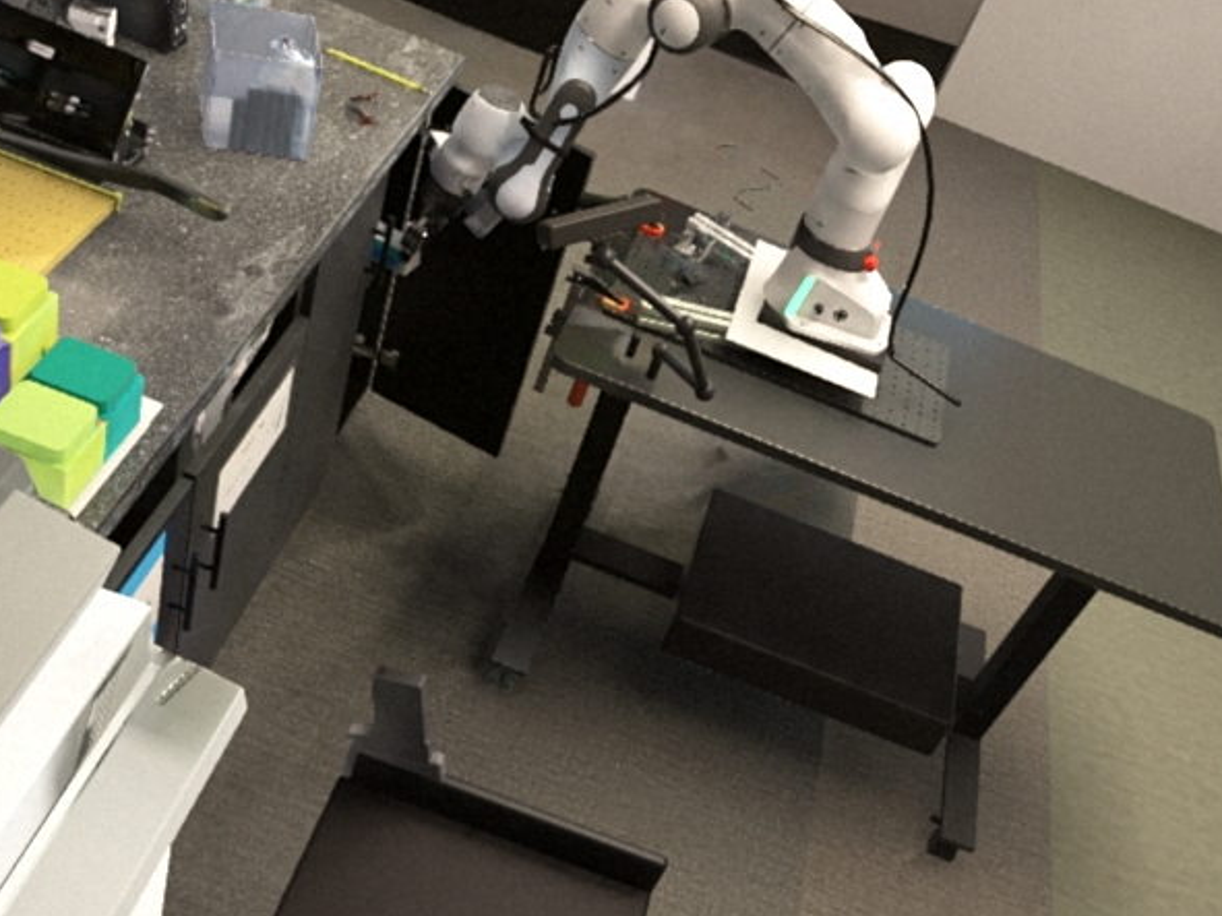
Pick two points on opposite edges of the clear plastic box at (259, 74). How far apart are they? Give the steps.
Physical size ≈ 21.8 cm
Opposite edges: (249, 154), (269, 8)
Apparent size = √((269 - 249)² + (154 - 8)²) = 147 px
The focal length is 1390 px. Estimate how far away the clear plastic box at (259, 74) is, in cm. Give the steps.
Distance = focal length · physical size / apparent size = 1390 · 21.8 / 147 = 206.1 cm
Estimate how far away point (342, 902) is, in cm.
161.4
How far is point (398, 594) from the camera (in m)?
2.716
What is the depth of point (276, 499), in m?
2.352
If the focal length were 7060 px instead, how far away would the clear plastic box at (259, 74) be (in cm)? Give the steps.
Distance = focal length · physical size / apparent size = 7060 · 21.8 / 147 = 1047.0 cm
